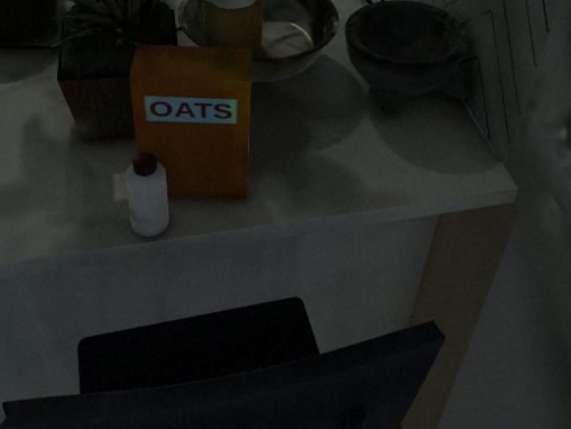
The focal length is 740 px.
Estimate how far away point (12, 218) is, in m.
1.00
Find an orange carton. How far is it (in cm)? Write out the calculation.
Position in the image: (197, 88)
Edges: (133, 119), (248, 123)
Span in pixels = √((248 − 133)² + (123 − 119)²) = 115 px
Actual span ≈ 14.7 cm
Depth = focal length × actual span ÷ span in pixels = 740 × 14.7 ÷ 115 = 94.6 cm
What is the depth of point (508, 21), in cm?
110.3
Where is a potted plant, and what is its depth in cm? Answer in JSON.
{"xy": [108, 105], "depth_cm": 107.1}
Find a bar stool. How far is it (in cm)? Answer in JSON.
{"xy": [152, 427], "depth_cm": 79.5}
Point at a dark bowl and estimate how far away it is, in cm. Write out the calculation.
Position in the image: (406, 37)
Edges: (352, 64), (468, 44)
Span in pixels = √((468 − 352)² + (64 − 44)²) = 118 px
Actual span ≈ 19.0 cm
Depth = focal length × actual span ÷ span in pixels = 740 × 19.0 ÷ 118 = 119.2 cm
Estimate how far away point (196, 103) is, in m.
0.94
